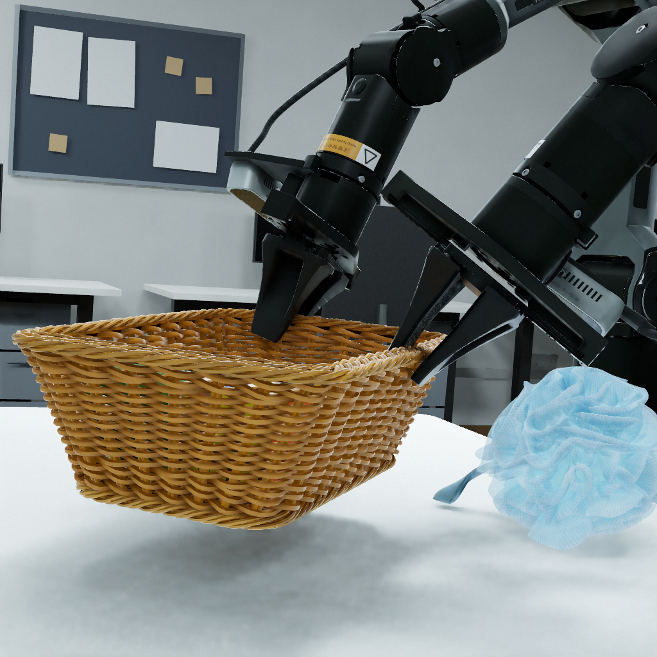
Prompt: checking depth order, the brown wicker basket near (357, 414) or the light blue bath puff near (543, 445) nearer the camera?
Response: the brown wicker basket

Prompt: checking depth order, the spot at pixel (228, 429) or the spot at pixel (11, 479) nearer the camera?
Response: the spot at pixel (228, 429)

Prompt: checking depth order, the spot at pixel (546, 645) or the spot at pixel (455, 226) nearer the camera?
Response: the spot at pixel (546, 645)

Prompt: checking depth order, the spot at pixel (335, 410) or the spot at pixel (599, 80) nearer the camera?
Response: the spot at pixel (335, 410)

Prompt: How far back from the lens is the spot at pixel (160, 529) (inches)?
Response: 27.3 in

